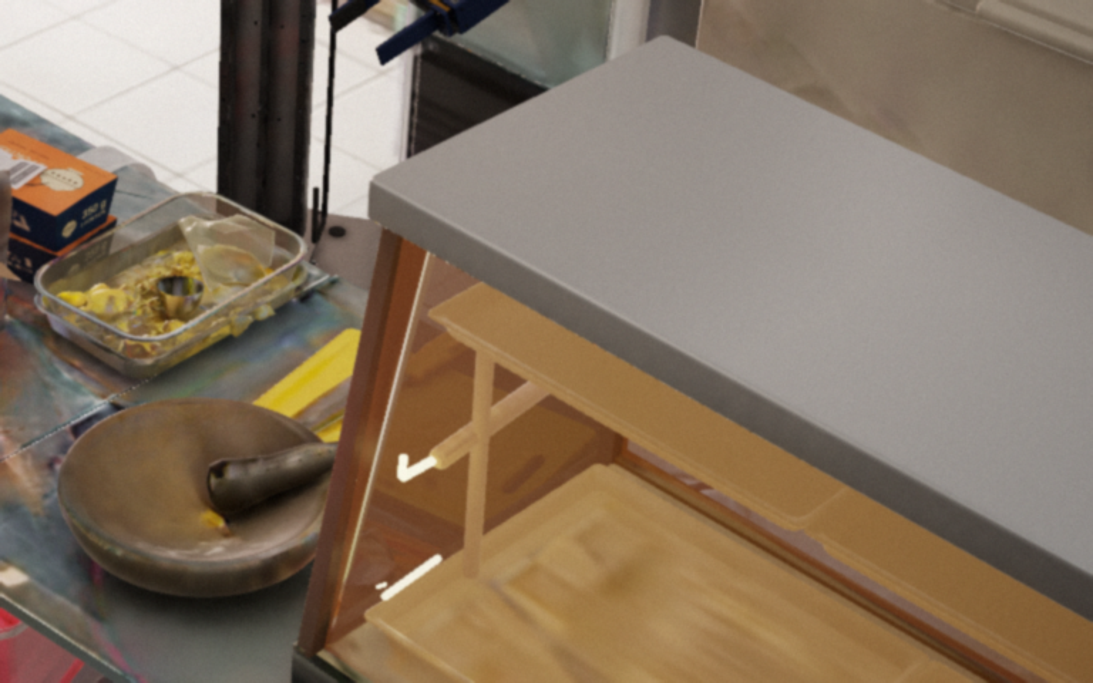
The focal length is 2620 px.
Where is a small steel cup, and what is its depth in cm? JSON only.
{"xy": [181, 298], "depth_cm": 307.2}
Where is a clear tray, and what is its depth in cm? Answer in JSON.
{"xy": [94, 347], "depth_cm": 303.7}
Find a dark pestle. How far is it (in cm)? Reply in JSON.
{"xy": [236, 484], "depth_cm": 276.0}
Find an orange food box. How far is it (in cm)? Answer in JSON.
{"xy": [61, 198], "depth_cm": 309.6}
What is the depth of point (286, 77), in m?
4.015
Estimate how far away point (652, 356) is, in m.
2.108
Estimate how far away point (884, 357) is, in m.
2.099
